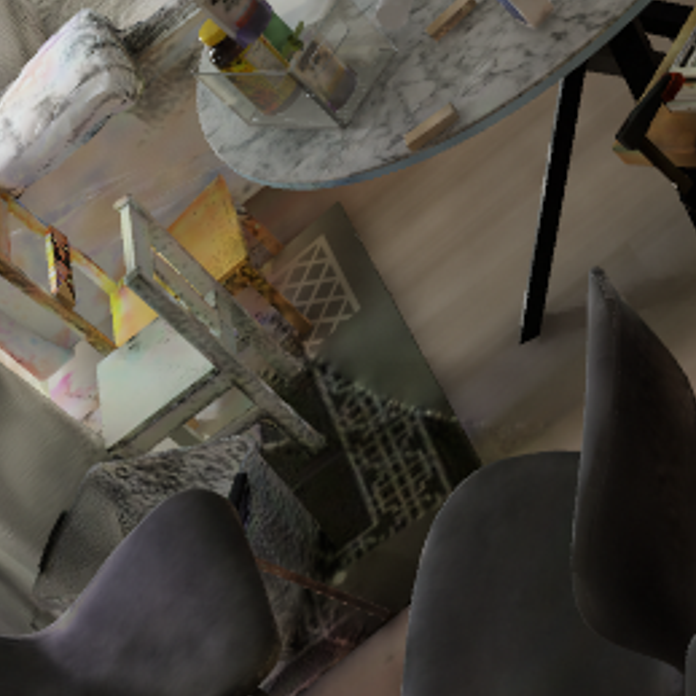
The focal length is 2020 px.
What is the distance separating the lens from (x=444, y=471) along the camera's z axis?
11.231ft

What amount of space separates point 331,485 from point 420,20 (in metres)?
1.045

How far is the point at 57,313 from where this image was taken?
3764 mm

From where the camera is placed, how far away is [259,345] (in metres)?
3.796

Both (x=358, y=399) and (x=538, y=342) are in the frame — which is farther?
(x=358, y=399)

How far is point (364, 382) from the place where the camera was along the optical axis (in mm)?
3724

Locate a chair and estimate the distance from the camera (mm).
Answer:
(200, 608), 2861 mm

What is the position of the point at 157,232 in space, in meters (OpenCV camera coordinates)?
(-0.344, -0.208, 3.625)

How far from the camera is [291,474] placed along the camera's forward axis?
12.129 feet

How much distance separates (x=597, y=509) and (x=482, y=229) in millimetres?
1779

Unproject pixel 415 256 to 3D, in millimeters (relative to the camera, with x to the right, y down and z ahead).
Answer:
(128, -175, 3879)

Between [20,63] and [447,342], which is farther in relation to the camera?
[20,63]

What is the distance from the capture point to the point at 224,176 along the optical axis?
4.184 meters

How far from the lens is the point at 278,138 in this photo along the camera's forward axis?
2.897 meters

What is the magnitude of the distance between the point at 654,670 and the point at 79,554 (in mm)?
1516

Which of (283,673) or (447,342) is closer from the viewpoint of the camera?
(283,673)

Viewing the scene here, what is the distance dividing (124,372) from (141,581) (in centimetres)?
81.9

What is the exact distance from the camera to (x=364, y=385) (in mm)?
3719
